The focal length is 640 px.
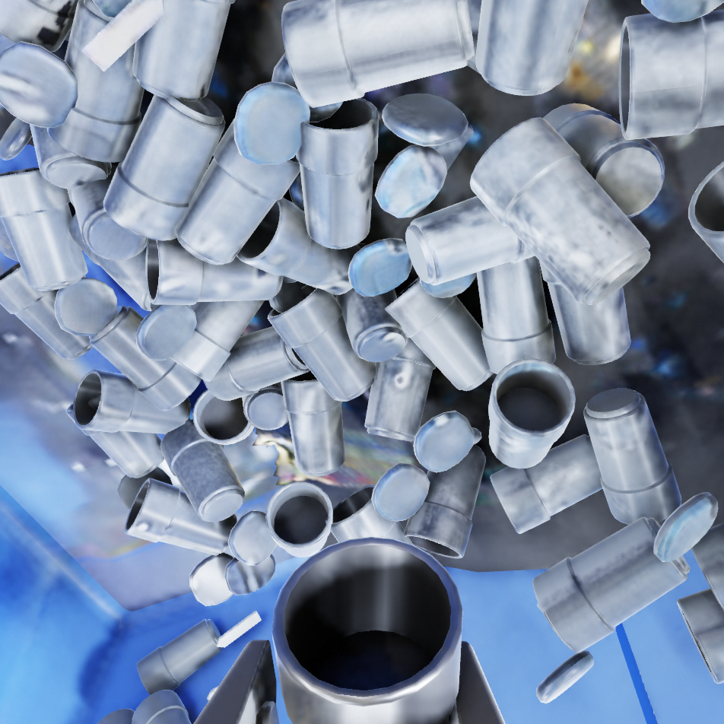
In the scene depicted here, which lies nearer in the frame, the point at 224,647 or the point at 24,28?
the point at 24,28

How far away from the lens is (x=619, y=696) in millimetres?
258

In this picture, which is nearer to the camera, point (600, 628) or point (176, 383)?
point (600, 628)

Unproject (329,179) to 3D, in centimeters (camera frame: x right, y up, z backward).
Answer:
(-1.0, 5.5, -19.1)

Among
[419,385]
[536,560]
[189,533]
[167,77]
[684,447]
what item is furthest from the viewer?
[536,560]

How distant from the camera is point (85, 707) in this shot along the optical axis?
0.402 meters

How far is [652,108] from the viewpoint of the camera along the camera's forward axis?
126 millimetres

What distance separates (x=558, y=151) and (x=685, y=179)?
0.308ft

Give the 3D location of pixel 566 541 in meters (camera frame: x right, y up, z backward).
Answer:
(0.098, -0.085, -0.303)

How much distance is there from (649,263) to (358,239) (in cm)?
11.0

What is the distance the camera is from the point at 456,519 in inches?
9.89

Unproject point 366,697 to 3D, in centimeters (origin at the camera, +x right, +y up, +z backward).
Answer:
(0.1, -3.9, -7.7)

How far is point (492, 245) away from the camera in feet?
0.627

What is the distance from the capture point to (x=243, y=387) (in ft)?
0.865

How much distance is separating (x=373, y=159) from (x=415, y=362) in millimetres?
84

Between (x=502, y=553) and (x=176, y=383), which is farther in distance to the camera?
(x=502, y=553)

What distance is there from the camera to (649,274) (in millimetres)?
232

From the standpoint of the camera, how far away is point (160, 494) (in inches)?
11.43

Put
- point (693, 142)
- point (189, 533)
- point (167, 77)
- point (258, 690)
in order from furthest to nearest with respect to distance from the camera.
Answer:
point (189, 533) > point (693, 142) > point (167, 77) > point (258, 690)

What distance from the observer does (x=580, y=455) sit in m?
0.243

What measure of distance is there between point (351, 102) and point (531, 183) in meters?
0.074

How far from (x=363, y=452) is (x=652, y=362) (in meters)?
0.144

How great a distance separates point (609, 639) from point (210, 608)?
25.3 cm
